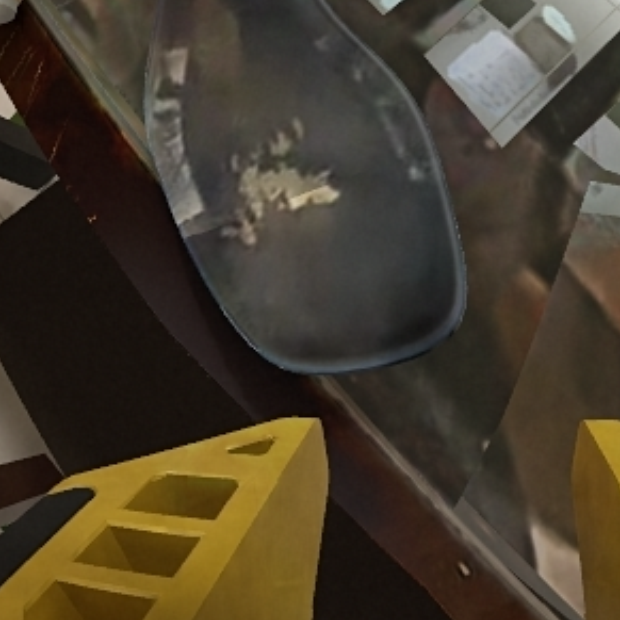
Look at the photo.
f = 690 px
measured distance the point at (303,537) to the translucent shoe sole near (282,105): 14cm.
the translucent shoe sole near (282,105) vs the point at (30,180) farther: The point at (30,180).
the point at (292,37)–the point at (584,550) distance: 16cm.
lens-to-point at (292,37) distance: 19cm.
